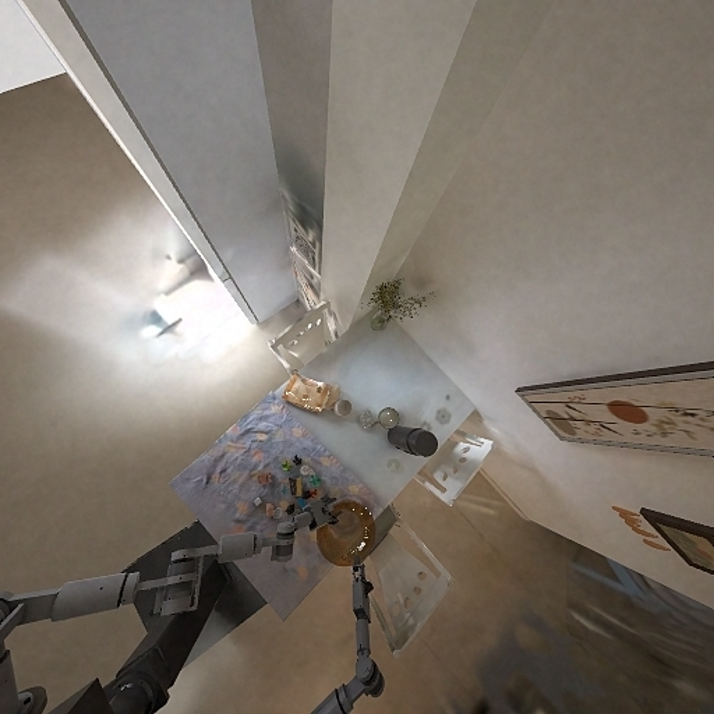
**Question:** What's the straight distance from the black thermos at column 395, row 435 over to the chair at column 395, row 572?
**Answer:** 0.721 m

**Question:** Please report the distance between the lens and the black thermos at column 395, row 435.
**Answer:** 1.291 m

**Question:** how far between pixel column 222, row 621 and the orange tissue pack at column 308, row 398
**Answer:** 1.266 m

**Question:** Could you estimate how far pixel column 222, row 621 is from the camera?
**Answer:** 1.435 m

